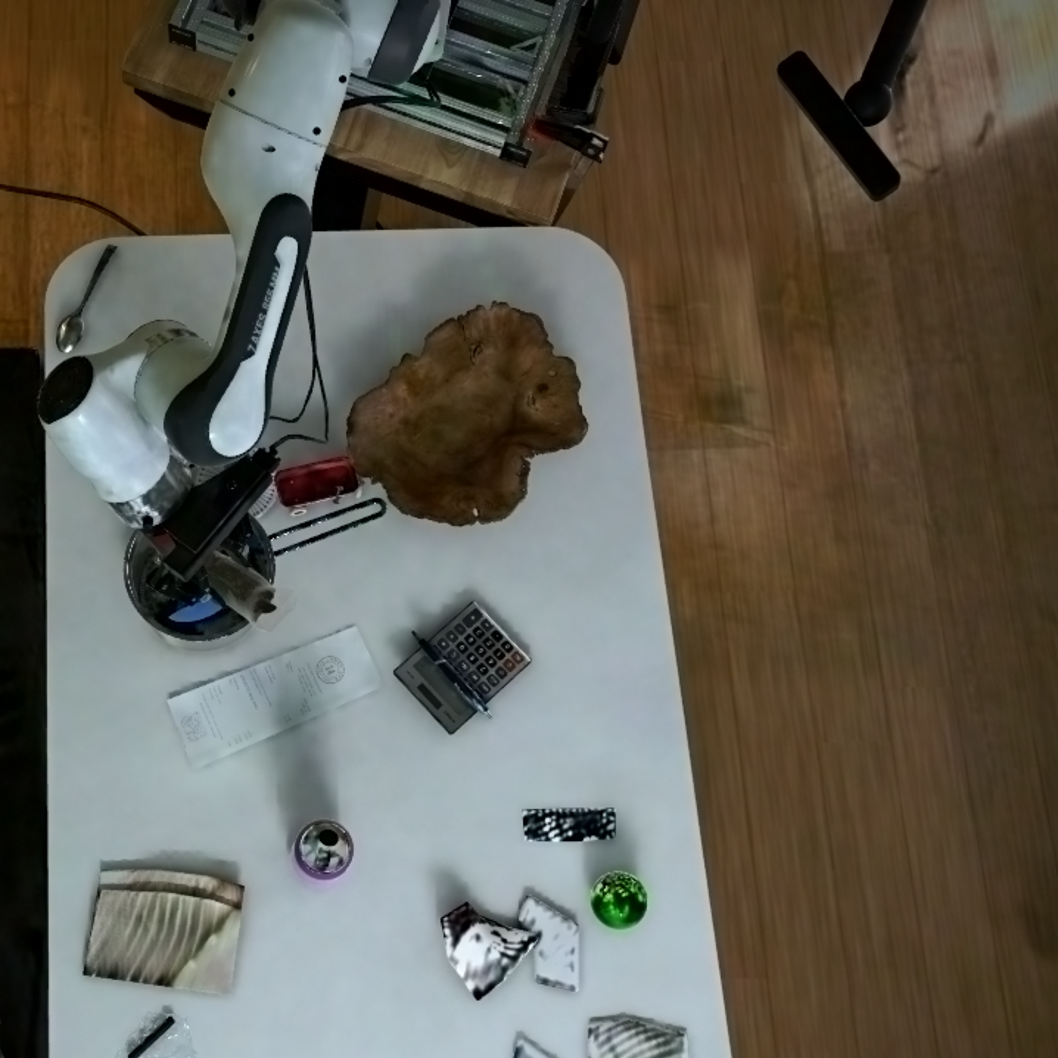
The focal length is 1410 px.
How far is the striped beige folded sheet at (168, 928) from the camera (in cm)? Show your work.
Physical size ≈ 16.5 cm
Edge pixels: (92, 918), (238, 938)
Apparent size = √((238 - 92)² + (938 - 918)²) = 147 px
Distance = focal length × physical size / apparent size = 1410 × 16.5 / 147 = 158.3 cm
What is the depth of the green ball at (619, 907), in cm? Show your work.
Physical size ≈ 6.4 cm
Edge pixels: (619, 871), (619, 929)
Apparent size = 929 - 871 = 58 px
Distance = focal length × physical size / apparent size = 1410 × 6.4 / 58 = 155.6 cm
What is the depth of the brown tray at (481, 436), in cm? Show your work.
Physical size ≈ 29.3 cm
Edge pixels: (387, 499), (552, 345)
Apparent size = √((552 - 387)² + (499 - 345)²) = 226 px
Distance = focal length × physical size / apparent size = 1410 × 29.3 / 226 = 182.8 cm
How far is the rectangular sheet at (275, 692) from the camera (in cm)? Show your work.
Physical size ≈ 24.5 cm
Edge pixels: (180, 735), (368, 652)
Apparent size = √((368 - 180)² + (735 - 652)²) = 206 px
Distance = focal length × physical size / apparent size = 1410 × 24.5 / 206 = 167.7 cm
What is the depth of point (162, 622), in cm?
169.7
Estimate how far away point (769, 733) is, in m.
2.462
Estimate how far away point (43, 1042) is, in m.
1.761
